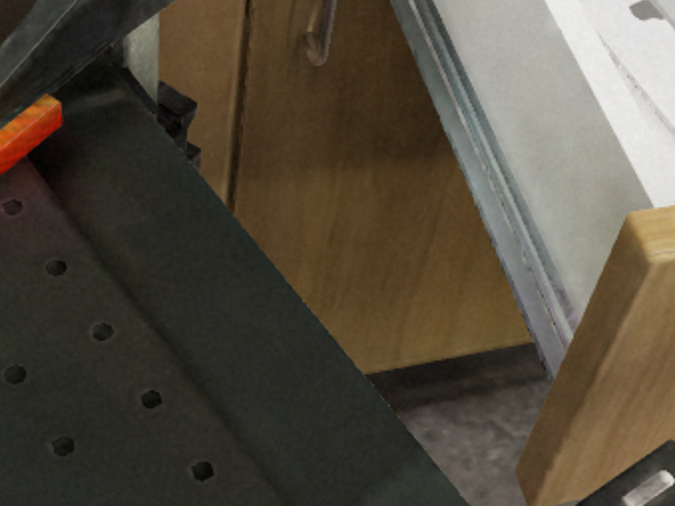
Q1. Along the viewing direction, how far away is the point at 642,124?
(a) 271 millimetres (b) 433 millimetres (c) 691 millimetres
A1. b

Q2. How far from the point at 445,106 is the point at 427,152?
(a) 377 millimetres (b) 178 millimetres
A2. a

Q3. Tell me how far into the scene the point at 427,152 sits, measured from the camera.
(a) 944 millimetres (b) 457 millimetres
A3. a

Q4. In terms of distance from the camera, does the point at 445,106 exceed the point at 26,393?
(a) Yes (b) No
A4. a

Q5. Say whether the point at 450,108 sits closer to the lens than the point at 198,325 does.
(a) No (b) Yes
A5. a

Q6. How far away does the point at 70,365 sit from the point where this was shot?
(a) 219 millimetres (b) 365 millimetres (c) 610 millimetres (d) 1018 millimetres
A6. b

Q7. What distance is there between the point at 26,393 and the point at 450,108?
(a) 143 millimetres (b) 265 millimetres
A7. b

